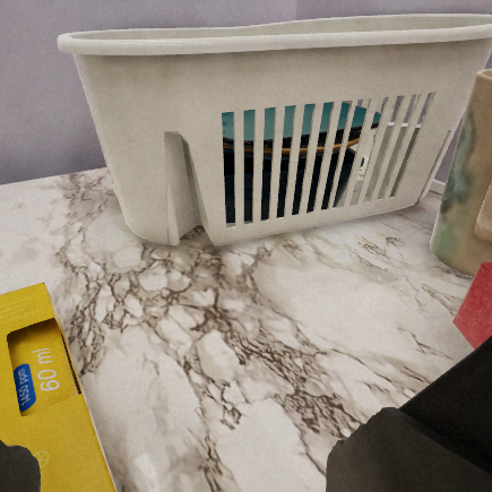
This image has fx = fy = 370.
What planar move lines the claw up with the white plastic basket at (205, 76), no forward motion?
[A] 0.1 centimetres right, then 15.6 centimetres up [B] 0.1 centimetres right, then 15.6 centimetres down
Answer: A
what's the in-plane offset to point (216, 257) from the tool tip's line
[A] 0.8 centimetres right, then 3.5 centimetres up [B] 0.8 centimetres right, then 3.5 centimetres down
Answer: A
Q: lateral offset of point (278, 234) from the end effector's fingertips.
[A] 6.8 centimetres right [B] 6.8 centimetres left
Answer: A
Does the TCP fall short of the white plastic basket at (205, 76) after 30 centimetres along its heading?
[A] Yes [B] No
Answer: B
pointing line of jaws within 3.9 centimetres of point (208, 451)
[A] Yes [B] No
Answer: B
